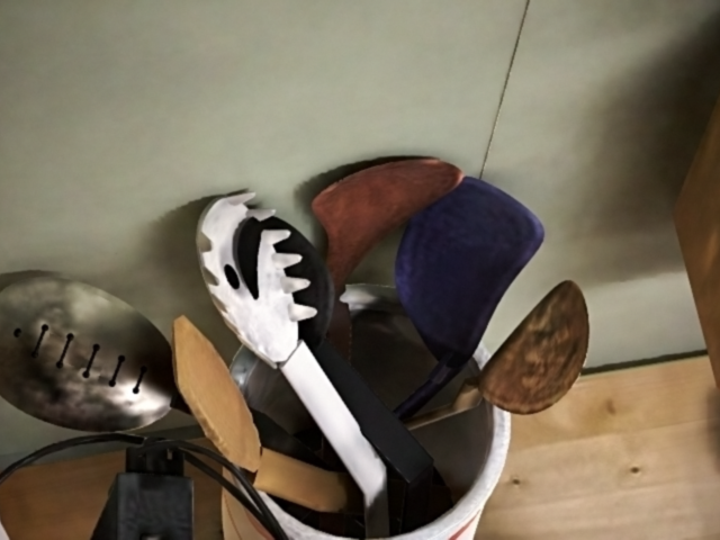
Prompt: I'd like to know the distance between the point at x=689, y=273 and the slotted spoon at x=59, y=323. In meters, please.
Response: 0.312

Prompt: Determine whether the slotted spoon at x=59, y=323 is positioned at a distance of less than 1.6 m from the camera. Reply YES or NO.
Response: YES

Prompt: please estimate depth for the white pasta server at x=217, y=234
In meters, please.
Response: 1.122

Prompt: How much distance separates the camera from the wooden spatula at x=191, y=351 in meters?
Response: 1.101

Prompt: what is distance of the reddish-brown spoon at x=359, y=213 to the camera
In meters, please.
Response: 1.148

